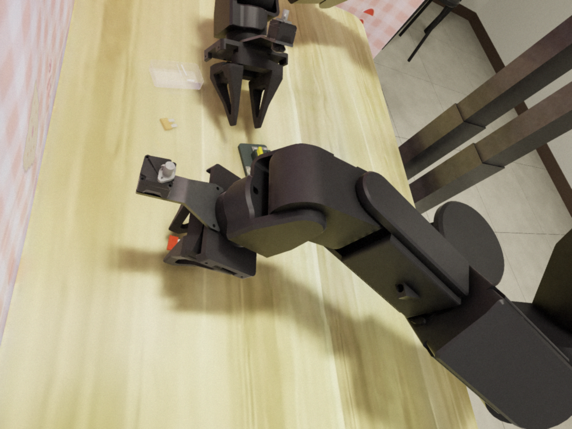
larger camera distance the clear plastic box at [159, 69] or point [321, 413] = clear plastic box at [159, 69]
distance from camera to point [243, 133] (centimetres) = 56.6
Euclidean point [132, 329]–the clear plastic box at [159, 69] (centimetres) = 36.6
